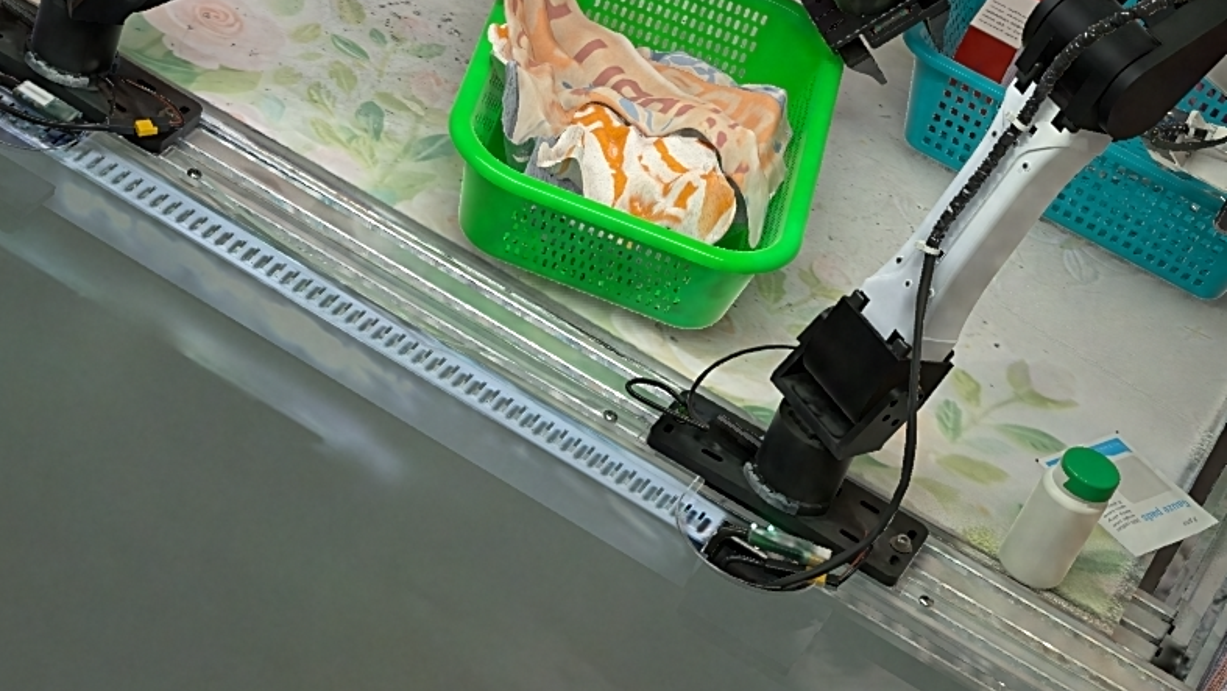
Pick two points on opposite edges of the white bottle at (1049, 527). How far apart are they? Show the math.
True span: about 4.9 cm
Edges: (1021, 510), (1083, 547)
Apparent span = sqrt((1083 - 1021)^2 + (547 - 510)^2) = 72 px
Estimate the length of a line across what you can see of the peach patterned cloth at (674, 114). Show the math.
True span: about 22.4 cm
Edges: (506, 41), (784, 162)
Apparent span = sqrt((784 - 506)^2 + (162 - 41)^2) = 303 px
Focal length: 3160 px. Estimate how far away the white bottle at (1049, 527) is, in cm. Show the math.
Distance from the camera = focal length * true span / apparent span = 3160 * 4.9 / 72 = 215.1 cm
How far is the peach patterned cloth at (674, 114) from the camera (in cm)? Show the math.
Distance from the camera = focal length * true span / apparent span = 3160 * 22.4 / 303 = 233.6 cm
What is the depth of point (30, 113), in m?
2.279
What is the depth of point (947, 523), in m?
2.233
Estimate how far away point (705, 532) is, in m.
2.163
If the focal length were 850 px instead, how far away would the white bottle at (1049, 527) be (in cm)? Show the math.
Distance from the camera = focal length * true span / apparent span = 850 * 4.9 / 72 = 57.8 cm
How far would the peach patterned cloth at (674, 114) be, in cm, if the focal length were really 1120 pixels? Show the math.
Distance from the camera = focal length * true span / apparent span = 1120 * 22.4 / 303 = 82.8 cm
